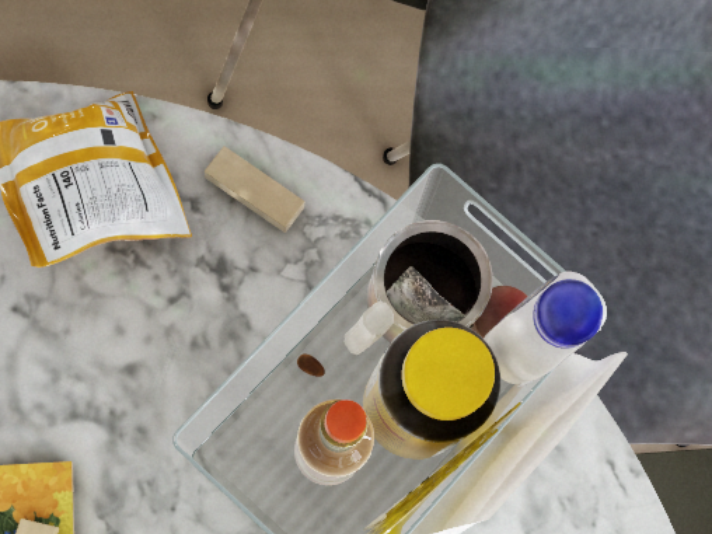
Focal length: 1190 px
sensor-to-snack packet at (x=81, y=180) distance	80.7 centimetres
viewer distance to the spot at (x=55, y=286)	86.4 centimetres
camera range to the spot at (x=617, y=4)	121.5 centimetres
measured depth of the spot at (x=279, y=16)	174.3 centimetres
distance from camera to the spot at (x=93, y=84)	169.3 centimetres
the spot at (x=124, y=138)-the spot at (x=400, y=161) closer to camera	The spot at (x=124, y=138)
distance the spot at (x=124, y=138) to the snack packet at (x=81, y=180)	4.7 centimetres
